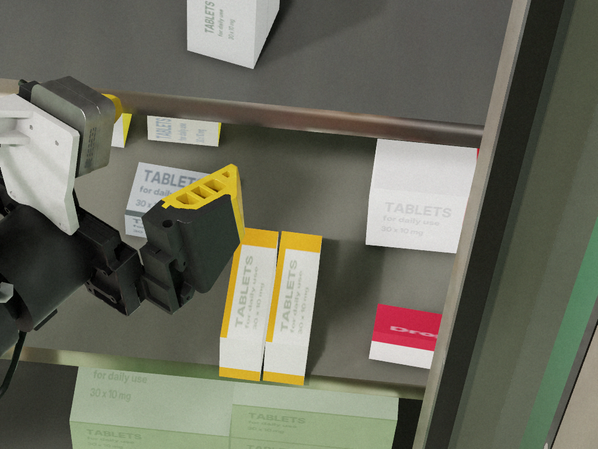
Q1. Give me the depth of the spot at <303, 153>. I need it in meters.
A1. 1.58 m

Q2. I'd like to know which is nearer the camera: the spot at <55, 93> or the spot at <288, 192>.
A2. the spot at <55, 93>

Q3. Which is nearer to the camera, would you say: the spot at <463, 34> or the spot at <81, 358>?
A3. the spot at <463, 34>

